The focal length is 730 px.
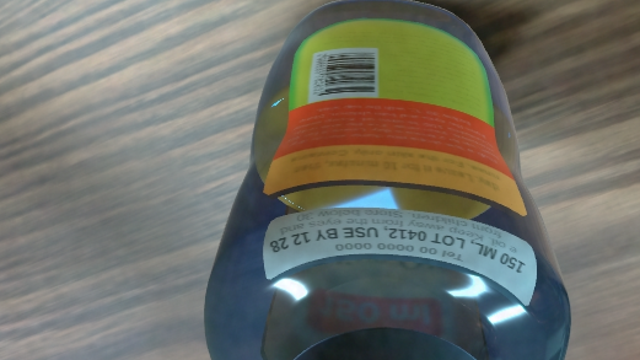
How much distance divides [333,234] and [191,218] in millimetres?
159

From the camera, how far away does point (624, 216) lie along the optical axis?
24.3 cm

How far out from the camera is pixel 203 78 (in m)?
0.23

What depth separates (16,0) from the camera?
0.22m

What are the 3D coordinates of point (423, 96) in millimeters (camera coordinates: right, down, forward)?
(22, -17, 152)

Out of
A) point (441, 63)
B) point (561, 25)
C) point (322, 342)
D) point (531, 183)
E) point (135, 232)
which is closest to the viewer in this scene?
point (322, 342)

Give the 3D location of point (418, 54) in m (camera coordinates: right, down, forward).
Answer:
(0.023, -0.030, 0.172)

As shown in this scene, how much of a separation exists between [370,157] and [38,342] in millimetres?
216

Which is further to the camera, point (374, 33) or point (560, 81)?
point (560, 81)

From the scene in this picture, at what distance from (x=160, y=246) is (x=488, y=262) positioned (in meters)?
0.18

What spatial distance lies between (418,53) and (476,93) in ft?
0.07

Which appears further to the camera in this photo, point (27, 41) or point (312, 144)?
point (27, 41)

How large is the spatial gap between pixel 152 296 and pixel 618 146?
0.17m

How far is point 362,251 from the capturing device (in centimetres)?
10.1

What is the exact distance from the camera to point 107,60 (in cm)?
22.9

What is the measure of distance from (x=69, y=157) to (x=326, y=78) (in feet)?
0.40

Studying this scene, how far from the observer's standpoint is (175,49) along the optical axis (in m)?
0.23

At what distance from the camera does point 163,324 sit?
0.919 feet

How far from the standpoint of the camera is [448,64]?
0.560ft

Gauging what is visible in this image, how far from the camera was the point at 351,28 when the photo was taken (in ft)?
0.61

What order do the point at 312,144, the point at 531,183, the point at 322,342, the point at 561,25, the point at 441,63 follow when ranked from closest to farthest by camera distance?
the point at 322,342, the point at 312,144, the point at 441,63, the point at 561,25, the point at 531,183

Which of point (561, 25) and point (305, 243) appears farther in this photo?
point (561, 25)

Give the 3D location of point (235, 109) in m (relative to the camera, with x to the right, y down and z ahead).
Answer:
(-0.027, -0.022, 0.234)
